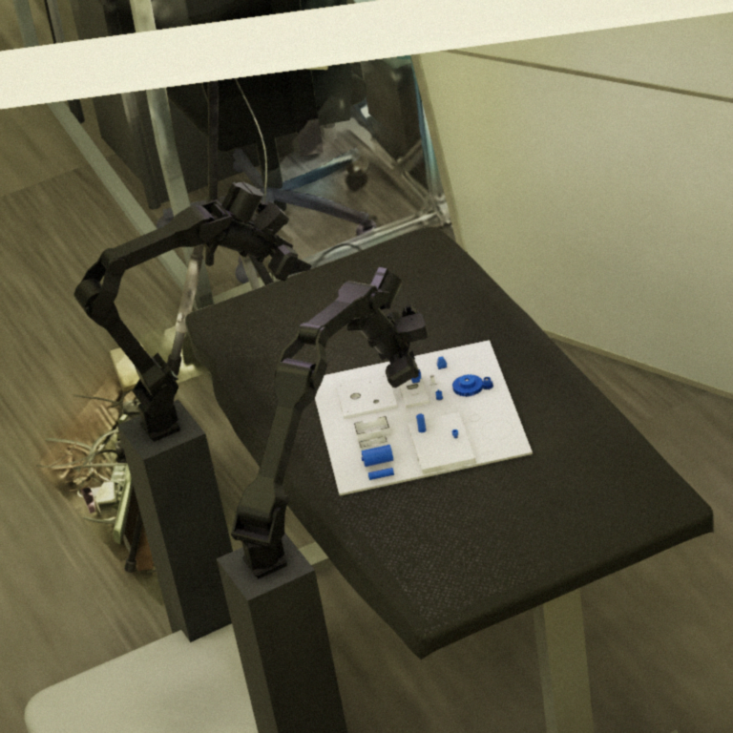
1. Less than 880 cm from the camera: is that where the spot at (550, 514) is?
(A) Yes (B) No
A
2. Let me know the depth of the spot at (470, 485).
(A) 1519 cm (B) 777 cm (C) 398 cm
C
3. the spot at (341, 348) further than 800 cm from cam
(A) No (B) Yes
A
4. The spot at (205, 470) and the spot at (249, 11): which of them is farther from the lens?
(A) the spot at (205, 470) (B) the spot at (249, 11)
B
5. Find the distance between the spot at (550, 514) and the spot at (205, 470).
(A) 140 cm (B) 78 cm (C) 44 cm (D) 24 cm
B
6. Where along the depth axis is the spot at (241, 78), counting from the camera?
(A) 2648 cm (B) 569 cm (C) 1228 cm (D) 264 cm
B
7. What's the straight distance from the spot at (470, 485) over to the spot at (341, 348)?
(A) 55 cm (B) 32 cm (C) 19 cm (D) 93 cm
A
